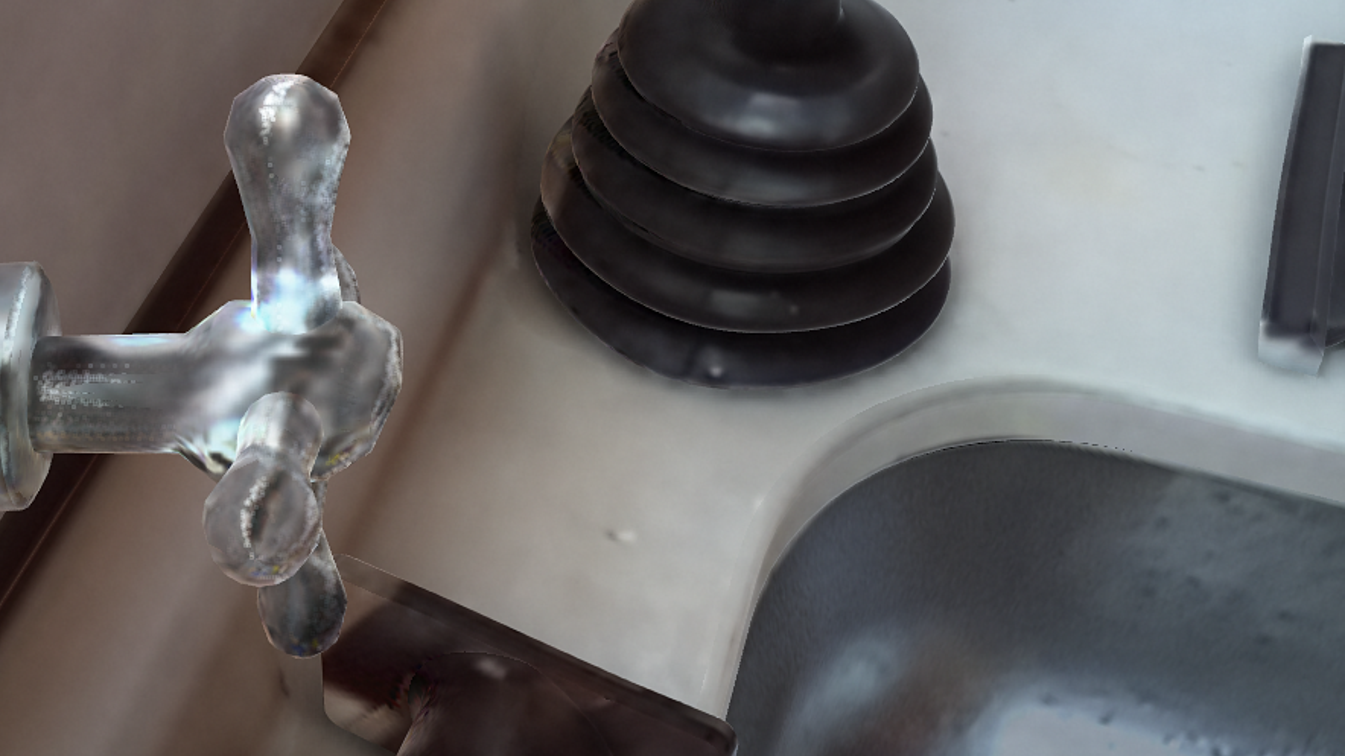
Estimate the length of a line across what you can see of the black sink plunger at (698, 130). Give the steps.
Actual span ≈ 9.6 cm
Opposite edges: (540, 183), (917, 57)
Span in pixels = √((917 − 540)² + (183 − 57)²) = 397 px
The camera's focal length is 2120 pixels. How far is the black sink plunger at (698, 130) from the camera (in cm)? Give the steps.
Distance = focal length × actual span / span in pixels = 2120 × 9.6 / 397 = 51.3 cm
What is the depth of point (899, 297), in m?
0.502
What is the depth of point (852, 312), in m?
0.496
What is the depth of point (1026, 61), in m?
0.617
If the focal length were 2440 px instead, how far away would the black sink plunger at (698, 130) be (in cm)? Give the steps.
Distance = focal length × actual span / span in pixels = 2440 × 9.6 / 397 = 59.0 cm
